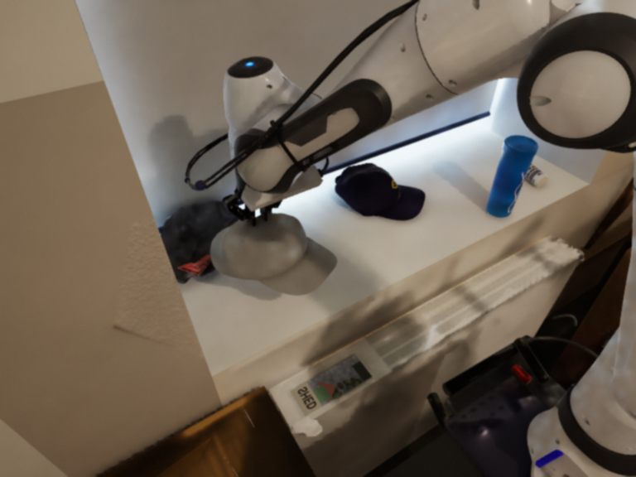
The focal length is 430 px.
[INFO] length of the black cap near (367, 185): 25 centimetres
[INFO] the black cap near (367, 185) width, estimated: 14 centimetres
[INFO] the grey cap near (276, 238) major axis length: 26 centimetres
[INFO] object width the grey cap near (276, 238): 16 centimetres
